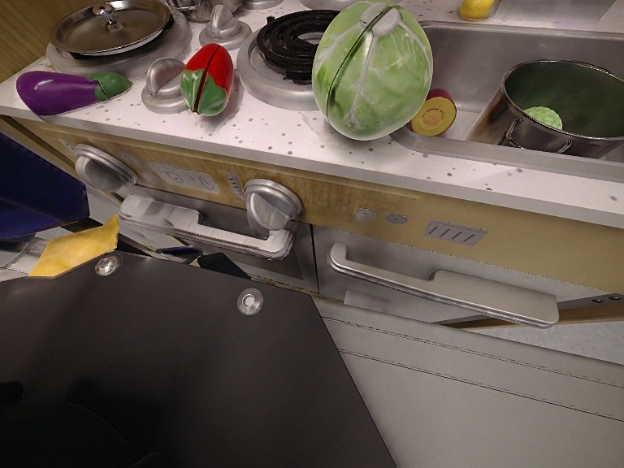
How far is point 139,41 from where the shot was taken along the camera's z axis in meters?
0.169

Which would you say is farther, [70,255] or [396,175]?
[396,175]

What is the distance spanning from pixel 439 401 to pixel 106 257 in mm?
118

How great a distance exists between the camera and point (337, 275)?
37.1 centimetres

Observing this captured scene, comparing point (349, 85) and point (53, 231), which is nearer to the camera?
point (349, 85)

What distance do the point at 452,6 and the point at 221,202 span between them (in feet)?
1.076

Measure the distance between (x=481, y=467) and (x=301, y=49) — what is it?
9.43 inches

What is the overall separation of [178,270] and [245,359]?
39 millimetres

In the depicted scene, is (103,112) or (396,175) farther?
(103,112)

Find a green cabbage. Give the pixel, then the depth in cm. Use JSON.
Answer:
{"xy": [341, 45], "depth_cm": 9.5}

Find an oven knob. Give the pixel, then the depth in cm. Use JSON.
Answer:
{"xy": [110, 172], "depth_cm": 23.2}

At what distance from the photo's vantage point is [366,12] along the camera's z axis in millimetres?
90

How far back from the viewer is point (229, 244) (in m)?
0.257

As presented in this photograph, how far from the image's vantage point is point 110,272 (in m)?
0.075

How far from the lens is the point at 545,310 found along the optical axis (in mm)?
211

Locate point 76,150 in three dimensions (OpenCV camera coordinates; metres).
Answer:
(-0.239, -0.085, 0.215)

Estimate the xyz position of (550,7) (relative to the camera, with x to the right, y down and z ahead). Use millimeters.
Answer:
(219, -208, 195)

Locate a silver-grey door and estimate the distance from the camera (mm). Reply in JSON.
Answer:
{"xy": [409, 283], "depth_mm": 229}

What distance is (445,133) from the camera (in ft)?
0.758

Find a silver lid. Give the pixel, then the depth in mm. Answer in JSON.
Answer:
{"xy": [144, 16], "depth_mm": 195}

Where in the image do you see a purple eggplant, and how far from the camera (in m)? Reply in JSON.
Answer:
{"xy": [71, 95], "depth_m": 0.166}

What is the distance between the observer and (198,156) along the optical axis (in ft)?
0.583
